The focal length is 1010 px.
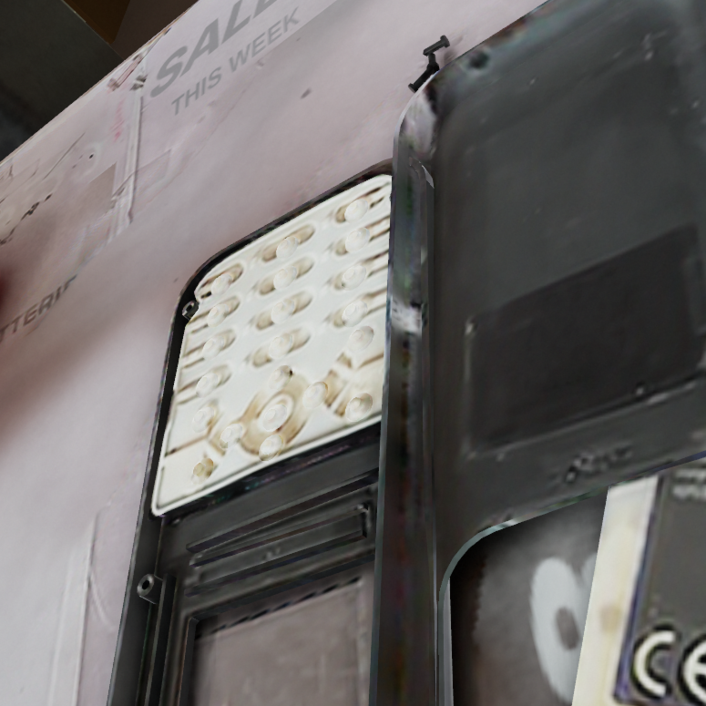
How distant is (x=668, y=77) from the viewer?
0.400ft

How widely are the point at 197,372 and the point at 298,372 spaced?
2.3 centimetres

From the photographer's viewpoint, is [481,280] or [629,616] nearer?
[629,616]

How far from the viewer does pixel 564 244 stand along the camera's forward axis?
0.390 ft

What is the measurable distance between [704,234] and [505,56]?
56mm

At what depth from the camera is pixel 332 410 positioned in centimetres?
13.1

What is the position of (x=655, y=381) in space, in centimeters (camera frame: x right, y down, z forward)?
(3.0, 0.3, 9.9)

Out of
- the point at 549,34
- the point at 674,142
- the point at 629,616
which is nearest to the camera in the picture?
the point at 629,616

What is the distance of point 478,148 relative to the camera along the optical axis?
0.143m

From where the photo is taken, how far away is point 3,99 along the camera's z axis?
1.589 feet

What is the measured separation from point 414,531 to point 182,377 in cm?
6.0

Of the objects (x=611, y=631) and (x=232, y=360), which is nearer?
(x=611, y=631)

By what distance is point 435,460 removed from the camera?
0.115 m

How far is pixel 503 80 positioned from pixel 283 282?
0.045 metres

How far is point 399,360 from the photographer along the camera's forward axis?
0.406 ft

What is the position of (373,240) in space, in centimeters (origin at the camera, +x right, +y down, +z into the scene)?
(0.3, -1.6, 14.6)

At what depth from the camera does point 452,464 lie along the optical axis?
0.113 m
